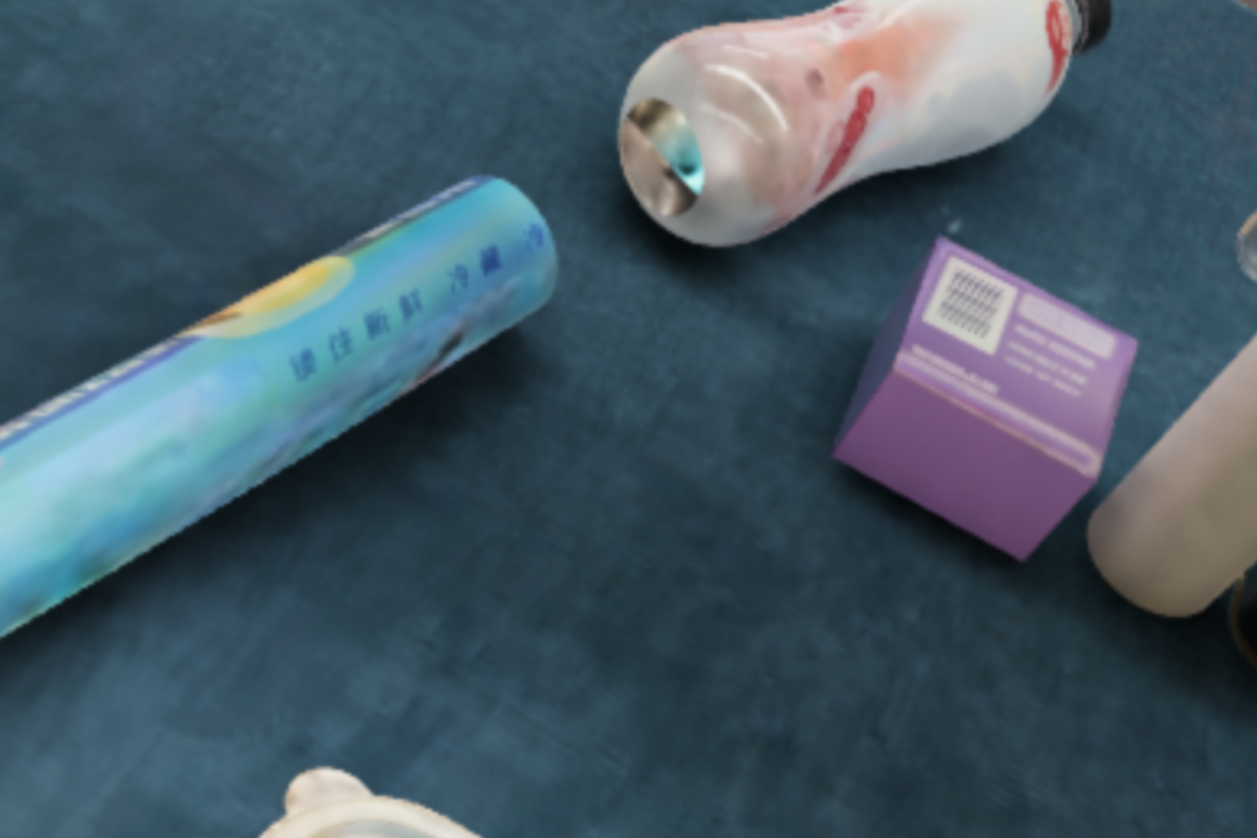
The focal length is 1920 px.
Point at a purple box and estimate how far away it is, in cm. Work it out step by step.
Position in the image: (927, 414)
Edges: (873, 340), (1100, 462)
Span in pixels = sqrt((1100 - 873)**2 + (462 - 340)**2) = 258 px
Real span ~ 8.3 cm
Distance from the camera = focal length * real span / span in pixels = 1920 * 8.3 / 258 = 61.8 cm
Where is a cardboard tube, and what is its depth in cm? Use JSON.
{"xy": [1216, 456], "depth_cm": 55.7}
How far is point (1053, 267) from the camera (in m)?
0.68
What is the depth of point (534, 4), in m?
0.68
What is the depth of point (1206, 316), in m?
0.69
